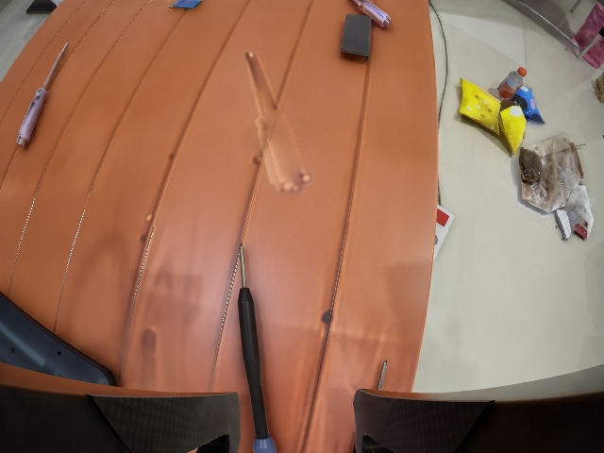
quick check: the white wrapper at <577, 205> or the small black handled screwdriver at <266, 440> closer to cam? the small black handled screwdriver
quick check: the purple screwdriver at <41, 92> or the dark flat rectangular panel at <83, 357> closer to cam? the dark flat rectangular panel
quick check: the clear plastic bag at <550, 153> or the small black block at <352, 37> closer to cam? the small black block
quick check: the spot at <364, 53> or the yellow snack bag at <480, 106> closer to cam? the spot at <364, 53>
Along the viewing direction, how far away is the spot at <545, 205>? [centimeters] about 66.1 cm
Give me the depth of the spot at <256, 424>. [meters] about 0.144 m
